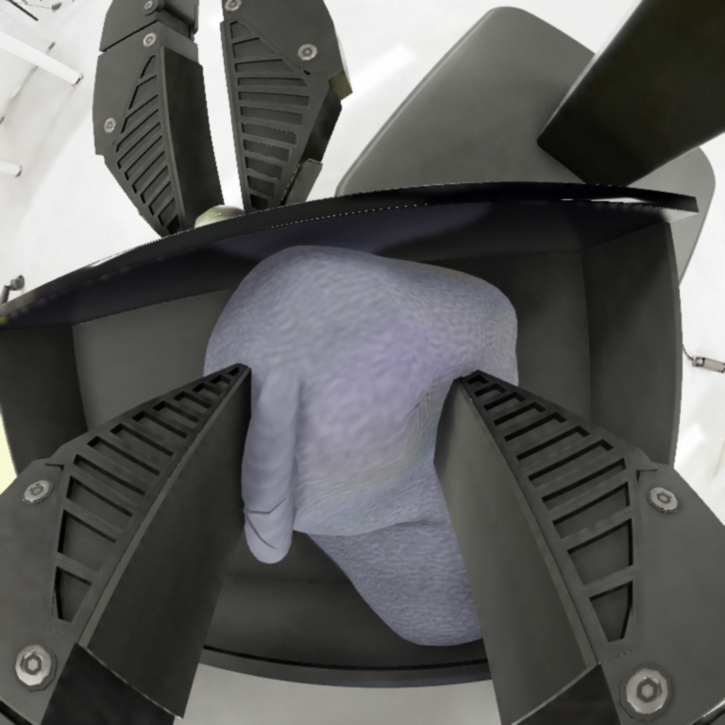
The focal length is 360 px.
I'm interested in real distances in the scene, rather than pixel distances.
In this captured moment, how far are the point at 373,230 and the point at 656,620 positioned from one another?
0.078 m

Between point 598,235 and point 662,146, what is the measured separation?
15.69 inches

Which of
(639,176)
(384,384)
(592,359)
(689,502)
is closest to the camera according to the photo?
(689,502)

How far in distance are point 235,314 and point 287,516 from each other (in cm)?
4.7

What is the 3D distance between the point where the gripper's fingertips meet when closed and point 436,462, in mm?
24

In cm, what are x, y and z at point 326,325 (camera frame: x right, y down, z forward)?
(-0.6, -0.7, 6.2)

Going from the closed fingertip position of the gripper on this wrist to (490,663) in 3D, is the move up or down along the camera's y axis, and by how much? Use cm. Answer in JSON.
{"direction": "down", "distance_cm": 3.0}

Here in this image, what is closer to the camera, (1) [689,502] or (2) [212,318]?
(1) [689,502]

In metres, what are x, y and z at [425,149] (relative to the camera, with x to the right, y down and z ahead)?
(0.095, -0.321, 0.469)

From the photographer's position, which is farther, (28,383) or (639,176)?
(639,176)

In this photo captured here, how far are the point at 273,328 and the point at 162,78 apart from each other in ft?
0.257

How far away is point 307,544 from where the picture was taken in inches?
5.21

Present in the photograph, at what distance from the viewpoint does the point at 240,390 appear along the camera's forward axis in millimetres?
66

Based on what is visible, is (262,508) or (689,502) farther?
(262,508)

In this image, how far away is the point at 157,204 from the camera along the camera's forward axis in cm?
8.2

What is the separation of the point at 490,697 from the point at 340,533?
0.225 ft

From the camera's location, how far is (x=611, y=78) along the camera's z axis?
0.754 feet

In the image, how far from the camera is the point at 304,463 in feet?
0.232

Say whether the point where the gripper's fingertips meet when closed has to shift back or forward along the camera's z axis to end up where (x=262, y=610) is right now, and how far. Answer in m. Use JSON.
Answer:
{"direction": "forward", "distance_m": 0.034}

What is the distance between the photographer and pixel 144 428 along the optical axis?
5.0 cm

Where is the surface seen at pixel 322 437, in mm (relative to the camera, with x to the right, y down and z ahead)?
(-8, 14, 67)

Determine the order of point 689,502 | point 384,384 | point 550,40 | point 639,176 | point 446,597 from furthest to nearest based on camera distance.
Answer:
point 550,40
point 639,176
point 446,597
point 384,384
point 689,502

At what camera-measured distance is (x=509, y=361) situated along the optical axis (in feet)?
0.290

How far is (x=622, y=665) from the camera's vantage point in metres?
0.016

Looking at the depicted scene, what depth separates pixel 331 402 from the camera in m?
0.065

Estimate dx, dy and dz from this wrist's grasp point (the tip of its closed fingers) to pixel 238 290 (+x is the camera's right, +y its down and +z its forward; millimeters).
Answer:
(-28, -30, 1)

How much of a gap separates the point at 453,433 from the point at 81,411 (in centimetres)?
17.1
